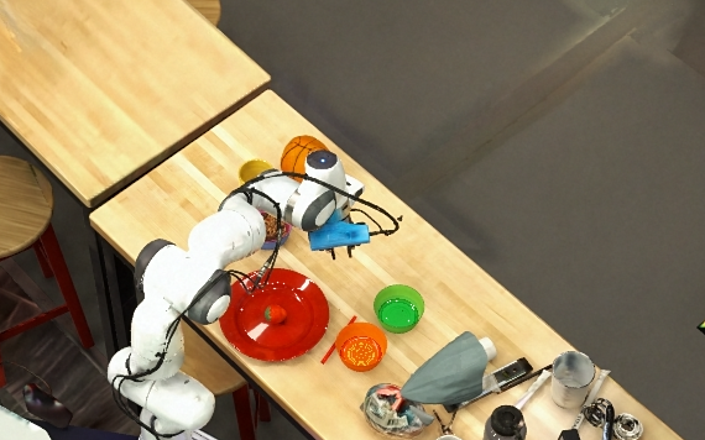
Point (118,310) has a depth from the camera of 473cm.
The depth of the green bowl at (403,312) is 425cm.
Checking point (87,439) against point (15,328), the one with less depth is point (87,439).
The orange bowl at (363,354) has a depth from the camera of 418cm.
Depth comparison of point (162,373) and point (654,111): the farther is point (654,111).
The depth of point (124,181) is 448cm.
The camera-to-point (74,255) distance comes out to 547cm.
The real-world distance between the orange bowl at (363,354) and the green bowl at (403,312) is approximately 15cm.
